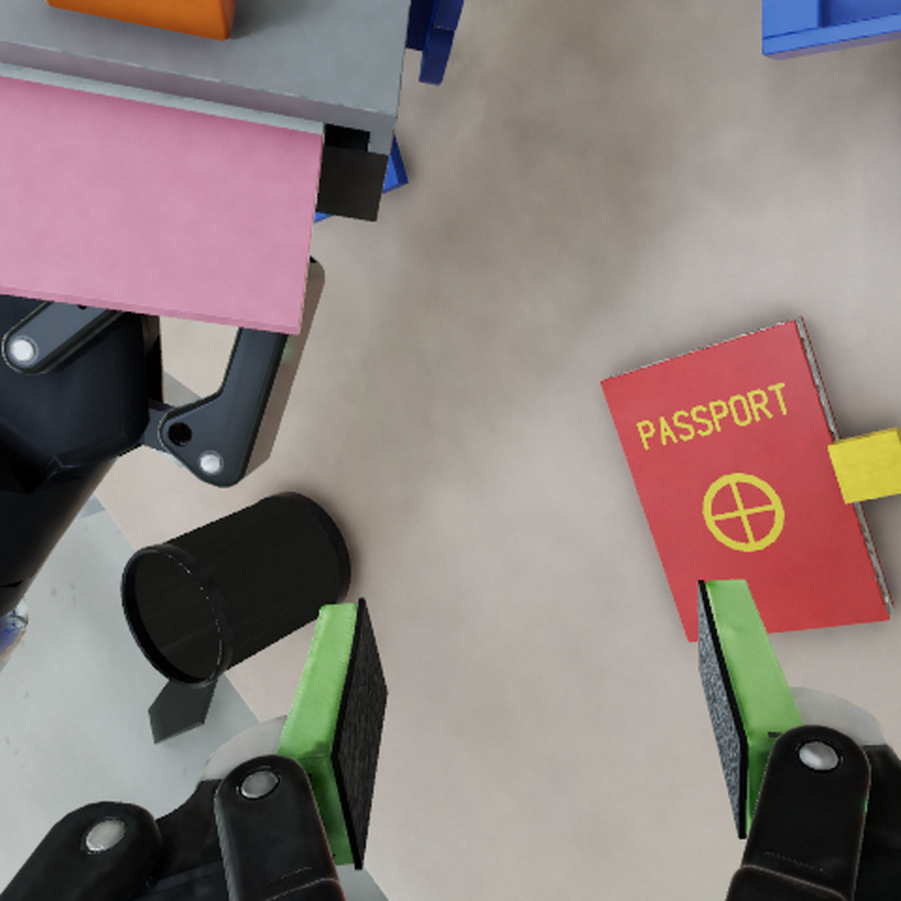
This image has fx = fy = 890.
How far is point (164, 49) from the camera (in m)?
0.14
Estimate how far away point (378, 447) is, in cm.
49.2
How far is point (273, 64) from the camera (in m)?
0.15
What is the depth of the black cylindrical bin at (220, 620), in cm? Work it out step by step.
Physical size ≈ 12.5 cm
Edges: (135, 640), (333, 520)
Size in pixels = √((333 - 135)² + (640 - 520)²) = 232 px
Distance from the camera = focal length · physical size / size in pixels = 890 · 12.5 / 232 = 48.0 cm
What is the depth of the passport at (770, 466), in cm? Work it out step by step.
Physical size ≈ 12.5 cm
Edges: (728, 339), (823, 626)
Size in pixels = √((823 - 728)² + (626 - 339)²) = 302 px
Distance from the camera = focal length · physical size / size in pixels = 890 · 12.5 / 302 = 36.8 cm
